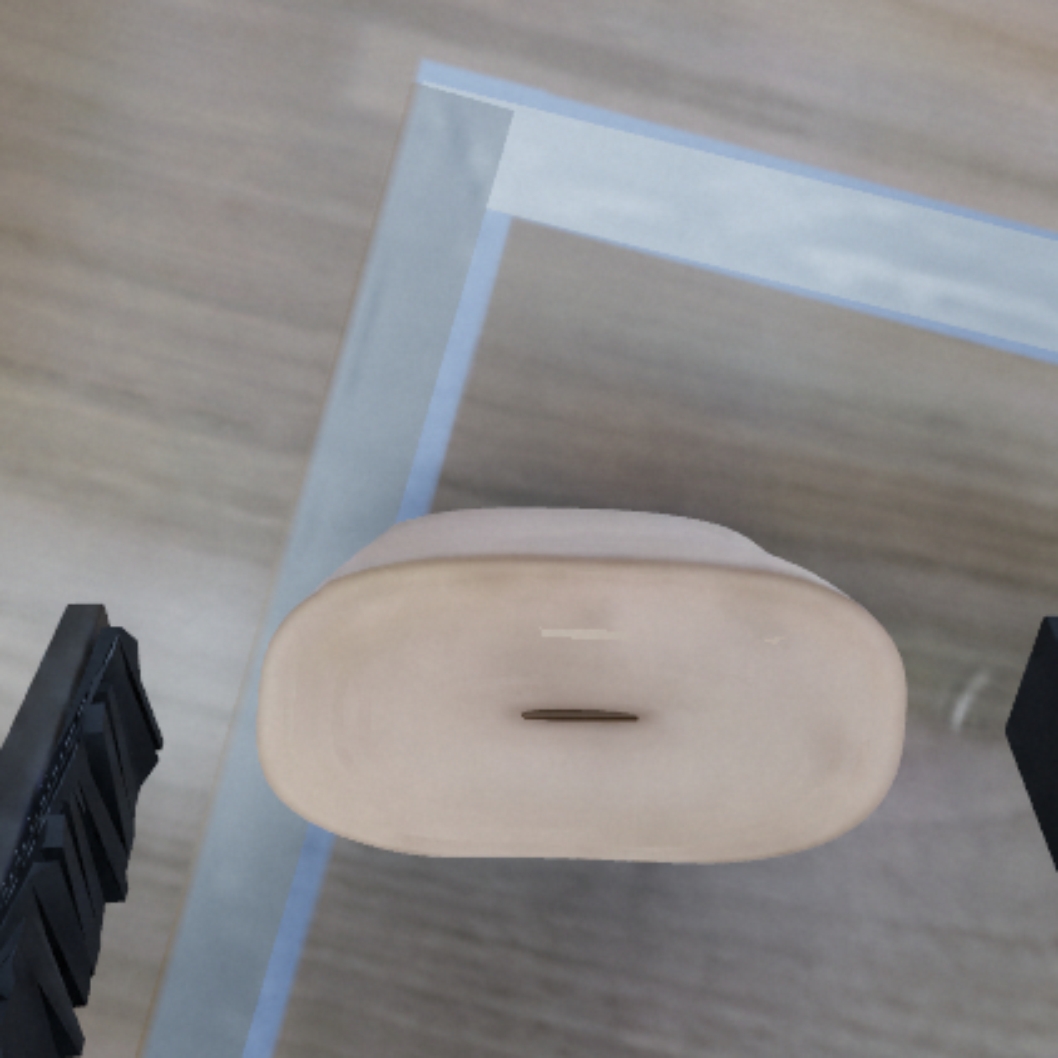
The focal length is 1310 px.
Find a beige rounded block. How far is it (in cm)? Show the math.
Location: (412, 748)
Edge pixels: (260, 676), (906, 692)
Span in pixels = sqrt((906 - 260)**2 + (692 - 676)**2) = 646 px
True span ~ 6.2 cm
Distance from the camera = focal length * true span / span in pixels = 1310 * 6.2 / 646 = 12.6 cm
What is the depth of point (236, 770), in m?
0.206
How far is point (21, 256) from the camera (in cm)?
20.2
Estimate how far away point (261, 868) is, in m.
0.207
